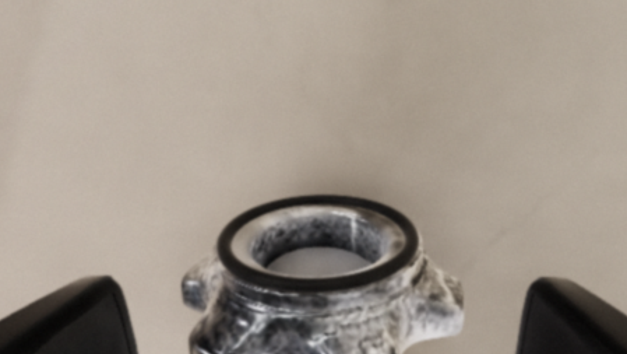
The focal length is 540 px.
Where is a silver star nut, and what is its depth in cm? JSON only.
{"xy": [379, 302], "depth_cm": 8.7}
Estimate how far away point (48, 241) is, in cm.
15.2
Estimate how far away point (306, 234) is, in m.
0.114
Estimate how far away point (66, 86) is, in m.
0.133
